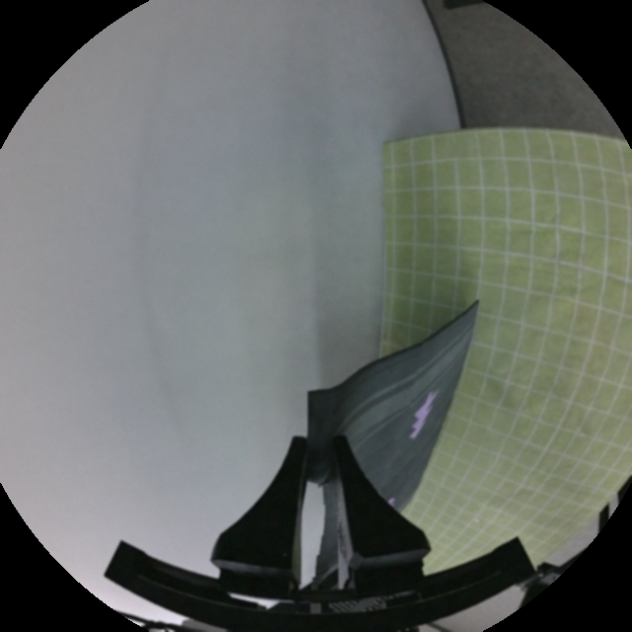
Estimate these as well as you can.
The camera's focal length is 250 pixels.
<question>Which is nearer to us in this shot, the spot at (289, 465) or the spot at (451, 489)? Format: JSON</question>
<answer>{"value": "spot at (289, 465)"}</answer>
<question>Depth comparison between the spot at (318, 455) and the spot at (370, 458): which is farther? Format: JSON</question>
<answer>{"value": "spot at (370, 458)"}</answer>
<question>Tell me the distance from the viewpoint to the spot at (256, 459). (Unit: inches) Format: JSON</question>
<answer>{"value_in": 12.6}</answer>
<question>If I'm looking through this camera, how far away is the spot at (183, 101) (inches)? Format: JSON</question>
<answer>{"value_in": 6.3}</answer>
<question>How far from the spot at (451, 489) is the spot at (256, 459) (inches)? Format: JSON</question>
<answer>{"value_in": 16.4}</answer>
